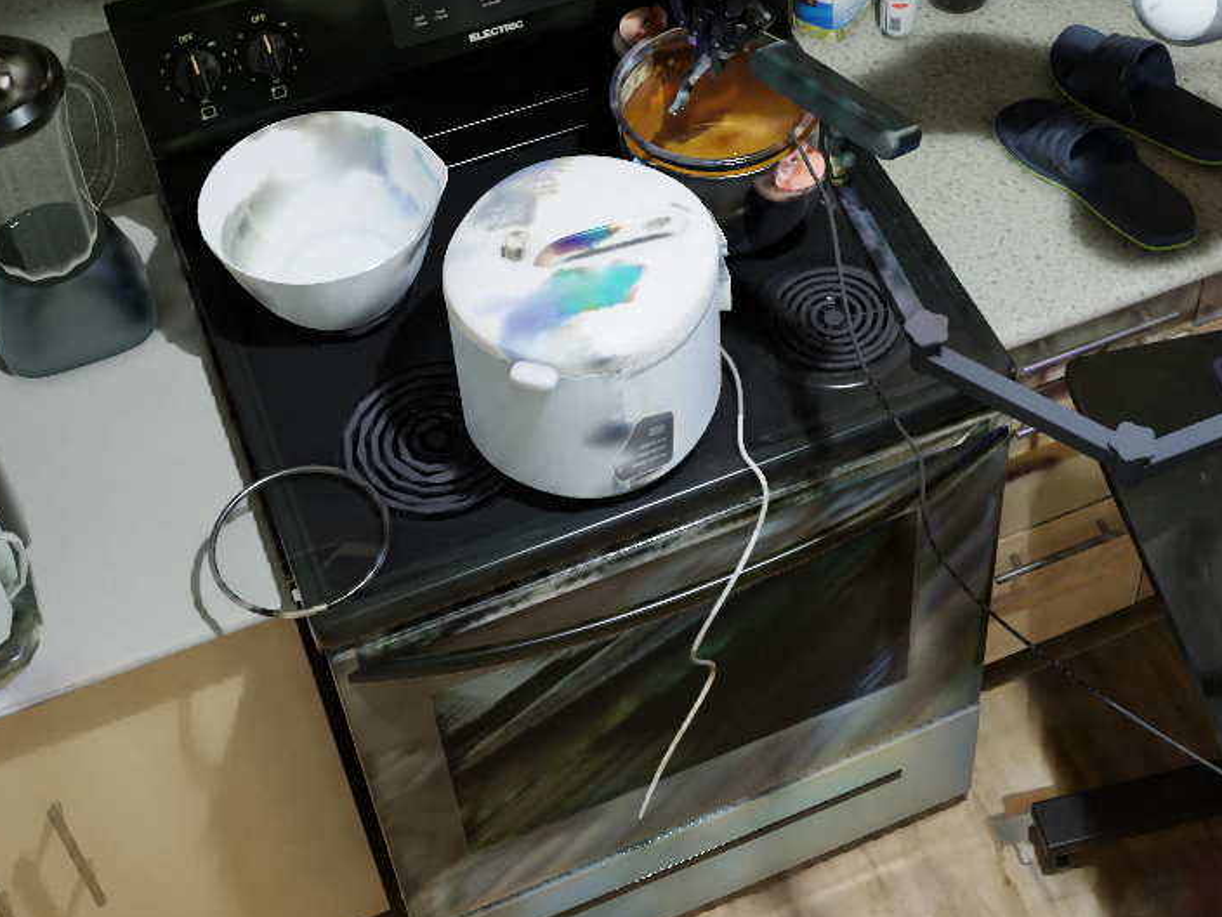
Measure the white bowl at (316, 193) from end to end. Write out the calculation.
True span ≈ 24.9 cm
Endpoints: (248, 290), (408, 130)
Span in the image = √((408 − 248)² + (290 − 130)²) = 226 px
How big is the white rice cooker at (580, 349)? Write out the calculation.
True span ≈ 33.1 cm
Endpoints: (573, 496), (590, 156)
Span in the image = √((590 − 573)² + (496 − 156)²) = 340 px
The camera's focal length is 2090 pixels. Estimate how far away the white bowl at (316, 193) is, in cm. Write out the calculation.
Depth = focal length × true span ÷ span in the image = 2090 × 24.9 ÷ 226 = 230.3 cm
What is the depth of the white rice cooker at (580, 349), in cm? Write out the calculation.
Depth = focal length × true span ÷ span in the image = 2090 × 33.1 ÷ 340 = 203.5 cm
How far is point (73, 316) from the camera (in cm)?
222.1
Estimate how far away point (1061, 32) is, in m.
2.62
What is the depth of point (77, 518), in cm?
212.8
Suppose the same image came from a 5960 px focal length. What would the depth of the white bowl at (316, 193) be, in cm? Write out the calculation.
Depth = focal length × true span ÷ span in the image = 5960 × 24.9 ÷ 226 = 656.7 cm
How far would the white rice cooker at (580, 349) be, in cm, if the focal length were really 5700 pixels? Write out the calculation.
Depth = focal length × true span ÷ span in the image = 5700 × 33.1 ÷ 340 = 554.9 cm
